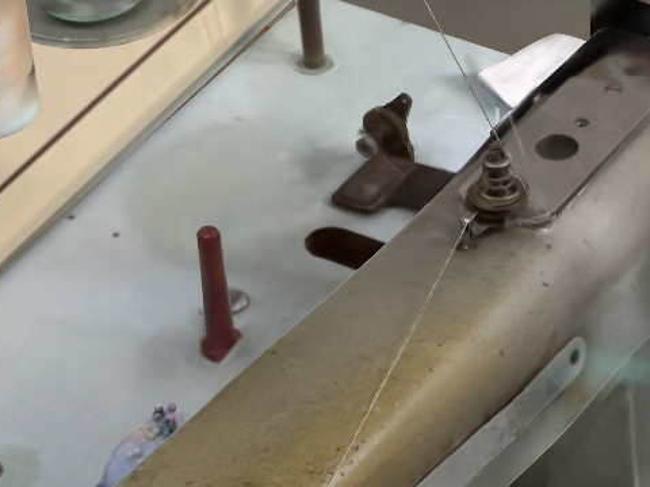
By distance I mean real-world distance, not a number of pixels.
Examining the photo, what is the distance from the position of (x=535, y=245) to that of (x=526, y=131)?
0.237 ft

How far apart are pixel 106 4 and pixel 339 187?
0.708ft

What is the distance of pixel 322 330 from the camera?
1.182 m

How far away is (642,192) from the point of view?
1.241 meters

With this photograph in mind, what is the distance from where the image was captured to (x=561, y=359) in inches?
47.82

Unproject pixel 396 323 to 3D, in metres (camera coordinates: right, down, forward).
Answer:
(0.027, 0.031, 1.181)

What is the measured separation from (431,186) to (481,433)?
42.1 centimetres

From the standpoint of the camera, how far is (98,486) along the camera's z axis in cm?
139.7

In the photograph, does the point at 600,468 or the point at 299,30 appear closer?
the point at 600,468

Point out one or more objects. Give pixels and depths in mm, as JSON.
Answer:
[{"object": "dull red spool pin", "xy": [217, 307], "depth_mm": 1483}, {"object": "dark metal bobbin winder", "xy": [393, 190], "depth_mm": 1589}]

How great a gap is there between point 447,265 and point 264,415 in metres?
0.112

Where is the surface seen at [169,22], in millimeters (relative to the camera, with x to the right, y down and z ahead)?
(-72, -102, 1418)

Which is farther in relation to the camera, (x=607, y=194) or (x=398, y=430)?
(x=607, y=194)

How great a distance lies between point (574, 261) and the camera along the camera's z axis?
3.986 feet

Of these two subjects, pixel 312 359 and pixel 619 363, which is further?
pixel 619 363

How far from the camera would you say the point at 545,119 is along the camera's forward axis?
127.3 centimetres

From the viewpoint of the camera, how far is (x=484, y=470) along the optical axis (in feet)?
3.920

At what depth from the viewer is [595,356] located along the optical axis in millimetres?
1236
